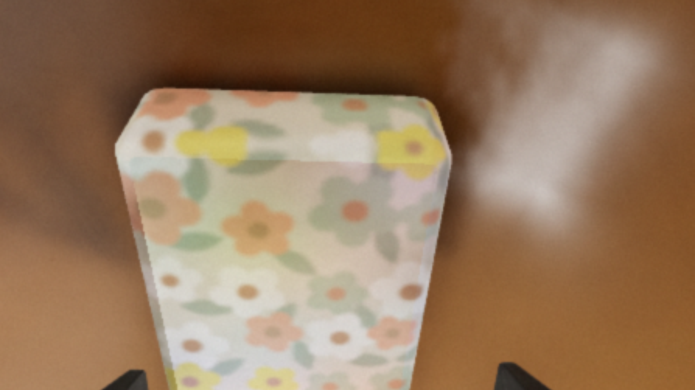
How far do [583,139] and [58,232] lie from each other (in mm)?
111

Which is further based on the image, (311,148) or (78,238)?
(78,238)

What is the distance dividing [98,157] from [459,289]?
0.279 feet

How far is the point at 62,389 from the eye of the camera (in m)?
0.153

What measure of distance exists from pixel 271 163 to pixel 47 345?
9.4cm

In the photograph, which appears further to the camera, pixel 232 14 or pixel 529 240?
pixel 529 240

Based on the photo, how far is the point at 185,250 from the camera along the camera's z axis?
9.9 cm

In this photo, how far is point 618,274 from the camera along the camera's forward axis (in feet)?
0.442

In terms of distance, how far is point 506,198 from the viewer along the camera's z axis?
12.0 cm

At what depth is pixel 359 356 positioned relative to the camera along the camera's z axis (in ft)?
0.384

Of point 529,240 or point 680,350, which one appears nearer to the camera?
point 529,240

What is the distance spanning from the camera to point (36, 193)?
0.116 m

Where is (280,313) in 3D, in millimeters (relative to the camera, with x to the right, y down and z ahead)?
(-13, 23, 108)

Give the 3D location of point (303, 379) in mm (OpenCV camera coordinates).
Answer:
(-9, 40, 121)

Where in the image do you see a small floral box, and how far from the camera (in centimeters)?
(272,302), 10.7 centimeters

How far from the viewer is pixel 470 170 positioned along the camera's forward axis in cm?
11.6

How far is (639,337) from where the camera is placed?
149 mm
